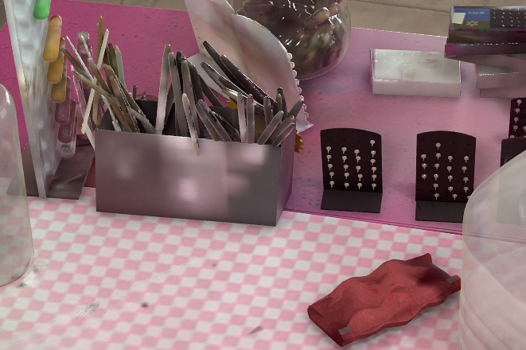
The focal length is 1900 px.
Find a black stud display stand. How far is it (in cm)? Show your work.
Position in the image: (448, 188)
Edge pixels: (416, 176), (474, 177)
Apparent size = √((474 − 416)² + (177 − 176)²) = 58 px
Actual size ≈ 5.7 cm
Distance from the camera = focal length × actual size / apparent size = 1900 × 5.7 / 58 = 186.7 cm
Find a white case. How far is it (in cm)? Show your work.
Position in the image: (406, 74)
Edge pixels: (370, 71), (460, 75)
Apparent size = √((460 − 370)² + (75 − 71)²) = 90 px
Actual size ≈ 9.8 cm
Distance from the camera = focal length × actual size / apparent size = 1900 × 9.8 / 90 = 206.9 cm
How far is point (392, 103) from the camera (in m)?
2.053
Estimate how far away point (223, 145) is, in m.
1.835
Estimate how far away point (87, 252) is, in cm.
185.5
